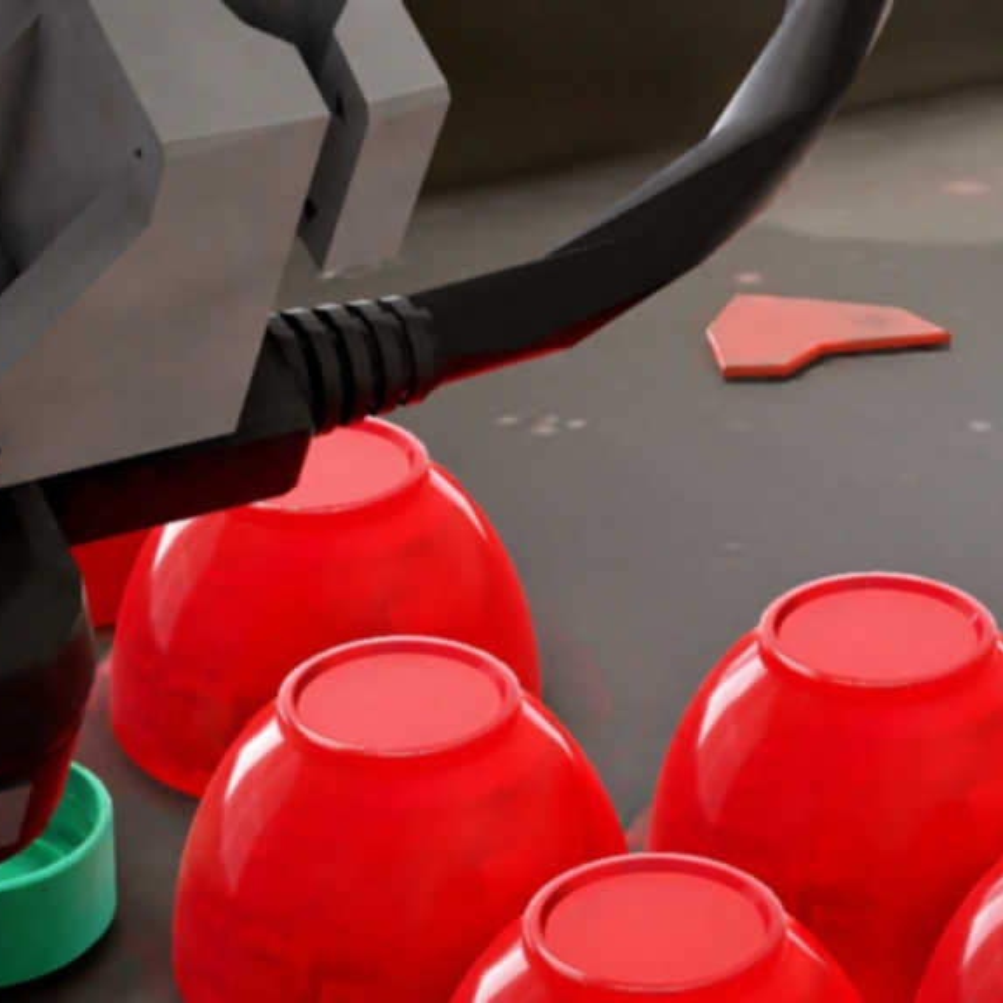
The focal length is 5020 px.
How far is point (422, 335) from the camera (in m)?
0.32
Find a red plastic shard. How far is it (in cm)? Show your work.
Pixel: (733, 345)
Endpoints: (707, 335), (950, 335)
Apparent size = 950 - 707 = 243 px
True size ~ 2.7 cm
Depth = focal length * true size / apparent size = 5020 * 2.7 / 243 = 55.8 cm
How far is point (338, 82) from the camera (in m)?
0.28
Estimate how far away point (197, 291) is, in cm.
28.2
